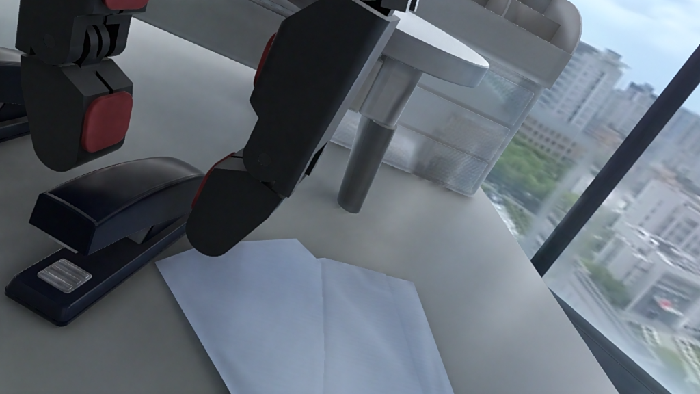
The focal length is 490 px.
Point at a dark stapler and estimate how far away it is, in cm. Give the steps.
Pixel: (119, 208)
Edge pixels: (6, 295), (183, 160)
Apparent size = √((183 - 6)² + (295 - 160)²) = 223 px
True size ≈ 10.4 cm
Depth = focal length × true size / apparent size = 490 × 10.4 / 223 = 22.9 cm
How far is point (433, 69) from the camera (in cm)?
30.1
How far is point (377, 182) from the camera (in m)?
0.508
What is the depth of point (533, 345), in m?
0.379
